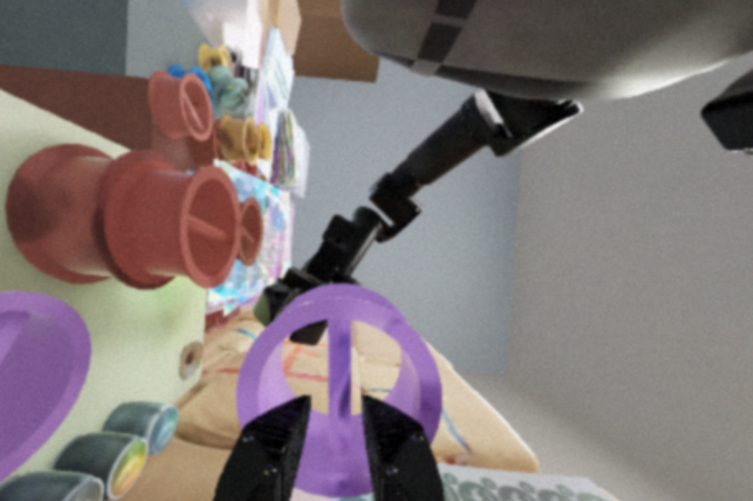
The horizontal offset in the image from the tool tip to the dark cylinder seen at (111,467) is twenty-three centimetres to the left.
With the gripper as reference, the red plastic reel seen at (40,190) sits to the left.
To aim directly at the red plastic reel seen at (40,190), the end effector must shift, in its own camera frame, up.
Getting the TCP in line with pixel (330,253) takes two centimetres to the left and nine centimetres up.
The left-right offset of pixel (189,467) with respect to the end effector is twenty-one centimetres to the left.
